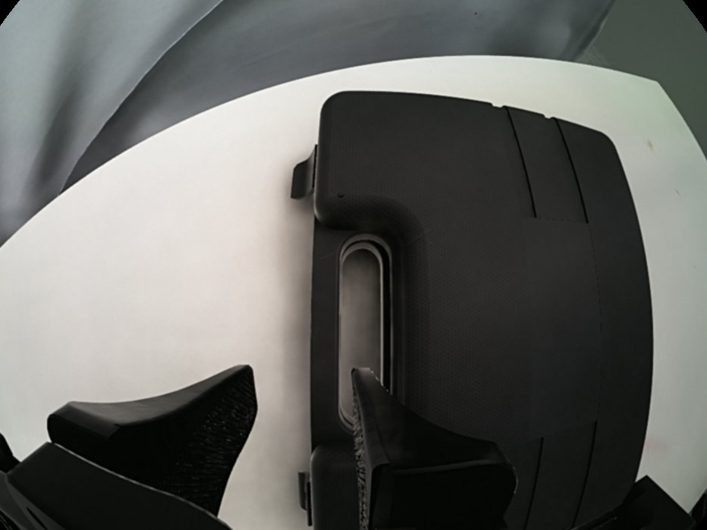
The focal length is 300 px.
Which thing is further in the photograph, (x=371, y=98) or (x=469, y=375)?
(x=371, y=98)

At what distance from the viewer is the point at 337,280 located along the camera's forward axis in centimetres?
13.9

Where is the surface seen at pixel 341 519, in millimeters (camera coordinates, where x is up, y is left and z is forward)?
(-115, 5, 99)

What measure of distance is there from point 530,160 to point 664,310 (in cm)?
22.9

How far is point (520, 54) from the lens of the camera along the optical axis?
1.837 ft

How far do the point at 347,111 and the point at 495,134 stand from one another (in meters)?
0.082

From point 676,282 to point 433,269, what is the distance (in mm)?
308

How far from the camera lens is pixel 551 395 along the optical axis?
0.110 metres

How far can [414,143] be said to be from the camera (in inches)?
5.45

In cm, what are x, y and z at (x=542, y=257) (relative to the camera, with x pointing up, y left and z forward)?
(0.4, -9.3, 12.5)

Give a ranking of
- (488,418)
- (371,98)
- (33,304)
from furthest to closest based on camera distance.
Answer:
(33,304)
(371,98)
(488,418)

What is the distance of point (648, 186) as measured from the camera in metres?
0.202

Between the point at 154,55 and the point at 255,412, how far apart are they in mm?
489

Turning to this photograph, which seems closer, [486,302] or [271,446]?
[486,302]

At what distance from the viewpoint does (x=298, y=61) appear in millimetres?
479

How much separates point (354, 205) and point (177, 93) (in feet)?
1.720

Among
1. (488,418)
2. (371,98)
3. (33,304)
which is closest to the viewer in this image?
(488,418)

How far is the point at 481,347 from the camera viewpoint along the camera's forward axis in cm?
11.6

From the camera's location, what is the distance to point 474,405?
11.1 cm

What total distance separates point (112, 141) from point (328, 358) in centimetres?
67.9

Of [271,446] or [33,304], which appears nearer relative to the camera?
[271,446]

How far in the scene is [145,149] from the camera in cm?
20.9

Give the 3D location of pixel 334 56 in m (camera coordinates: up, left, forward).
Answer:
(0.421, 0.036, 0.495)
